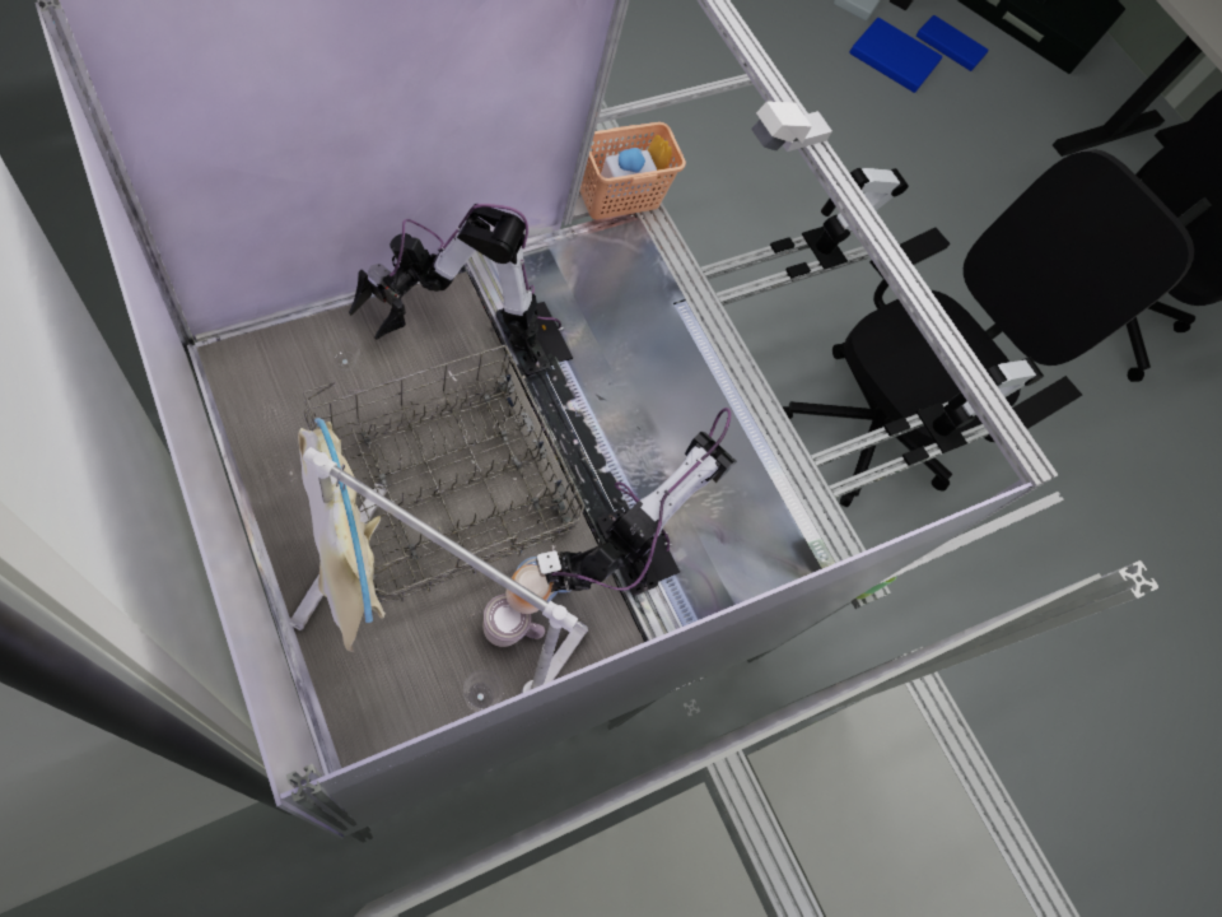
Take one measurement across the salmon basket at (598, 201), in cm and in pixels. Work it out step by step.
True size ≈ 23.4 cm
Edges: (624, 126), (638, 212)
Size in pixels = √((638 − 624)² + (212 − 126)²) = 87 px
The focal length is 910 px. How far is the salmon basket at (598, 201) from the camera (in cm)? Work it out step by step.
Distance = focal length × true size ÷ size in pixels = 910 × 23.4 ÷ 87 = 244.8 cm
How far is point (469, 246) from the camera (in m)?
2.01
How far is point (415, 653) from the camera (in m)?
1.97
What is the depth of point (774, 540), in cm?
218.5
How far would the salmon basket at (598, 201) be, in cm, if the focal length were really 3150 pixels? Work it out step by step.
Distance = focal length × true size ÷ size in pixels = 3150 × 23.4 ÷ 87 = 847.2 cm
